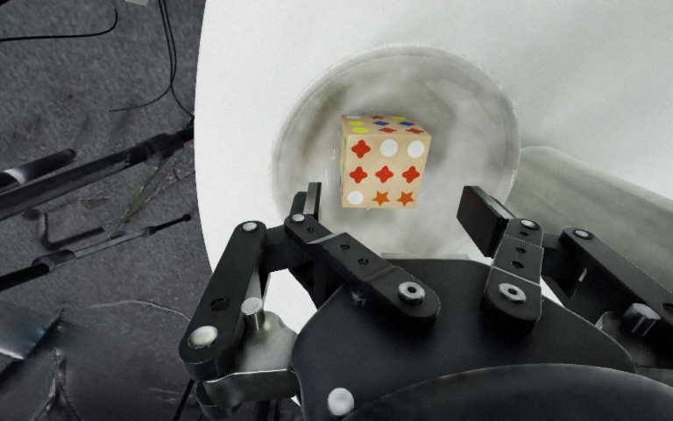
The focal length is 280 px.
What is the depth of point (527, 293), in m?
0.073
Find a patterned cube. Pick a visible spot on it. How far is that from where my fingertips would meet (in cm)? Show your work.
Where the fingertips would meet: at (386, 192), depth ≈ 17.0 cm
Patterned cube: at (388, 163), depth ≈ 18.4 cm
Ahead = object depth − fingertip depth = 18.4 − 17.0 = 1.4 cm
Right of the fingertips ≈ 0.4 cm
Down from the fingertips ≈ -2.0 cm
Distance = √(ahead² + right² + down²) = √(1.4² + 0.4² + (-2.0)²) = 2.5 cm
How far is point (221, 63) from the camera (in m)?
0.211
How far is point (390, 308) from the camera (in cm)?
7.0
